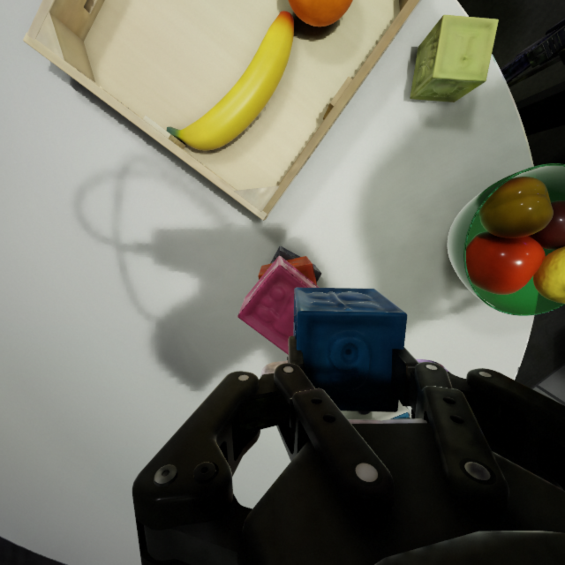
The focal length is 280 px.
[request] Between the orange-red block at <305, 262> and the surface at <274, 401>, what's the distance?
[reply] 18.5 centimeters
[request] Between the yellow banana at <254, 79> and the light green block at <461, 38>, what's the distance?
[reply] 20.3 centimeters
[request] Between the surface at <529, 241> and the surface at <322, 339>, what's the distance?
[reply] 29.7 centimeters
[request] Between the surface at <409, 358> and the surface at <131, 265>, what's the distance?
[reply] 35.7 centimeters
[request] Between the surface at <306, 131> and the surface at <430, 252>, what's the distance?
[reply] 21.9 centimeters
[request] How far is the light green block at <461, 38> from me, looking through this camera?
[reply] 27.4 centimeters
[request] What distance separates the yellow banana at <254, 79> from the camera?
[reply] 28.9 centimeters
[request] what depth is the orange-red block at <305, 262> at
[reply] 28.4 centimeters
